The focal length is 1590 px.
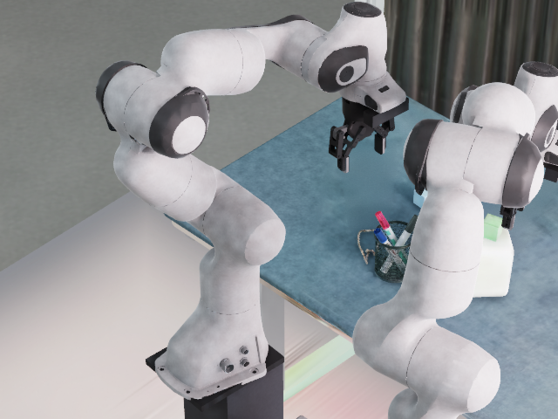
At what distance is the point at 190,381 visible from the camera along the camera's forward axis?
2960 millimetres

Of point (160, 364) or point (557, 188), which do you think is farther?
point (557, 188)

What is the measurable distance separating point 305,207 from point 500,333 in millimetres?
552

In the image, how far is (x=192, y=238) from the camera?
3.425 meters

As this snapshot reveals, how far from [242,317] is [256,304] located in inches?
1.51

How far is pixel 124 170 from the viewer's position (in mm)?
2616

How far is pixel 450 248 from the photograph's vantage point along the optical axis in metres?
2.399

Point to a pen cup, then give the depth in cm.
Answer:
[395,275], 323.6 cm

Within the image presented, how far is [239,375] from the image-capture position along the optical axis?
2991 mm

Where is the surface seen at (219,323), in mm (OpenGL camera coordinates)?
(-110, -210, -2943)

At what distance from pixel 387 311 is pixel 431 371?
4.66 inches

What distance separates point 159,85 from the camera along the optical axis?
255.9 cm

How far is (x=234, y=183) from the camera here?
2.844m

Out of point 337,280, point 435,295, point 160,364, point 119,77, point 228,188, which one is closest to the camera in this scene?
point 435,295

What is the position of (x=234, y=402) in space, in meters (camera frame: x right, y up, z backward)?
(-0.084, -0.367, -3.025)

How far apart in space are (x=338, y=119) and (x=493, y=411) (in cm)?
98.3

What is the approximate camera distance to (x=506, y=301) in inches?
125.04

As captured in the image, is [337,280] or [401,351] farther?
[337,280]
